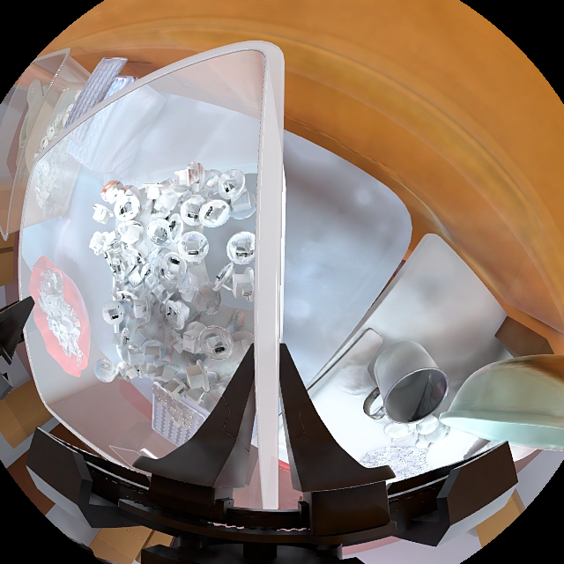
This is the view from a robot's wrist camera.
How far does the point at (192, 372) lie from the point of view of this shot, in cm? approx. 19 cm
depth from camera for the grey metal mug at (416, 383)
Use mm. approx. 284 mm
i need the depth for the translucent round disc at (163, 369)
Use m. approx. 0.21 m
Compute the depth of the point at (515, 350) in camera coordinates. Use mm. approx. 202 mm
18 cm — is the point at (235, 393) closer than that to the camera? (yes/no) yes
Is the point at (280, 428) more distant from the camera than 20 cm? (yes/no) yes
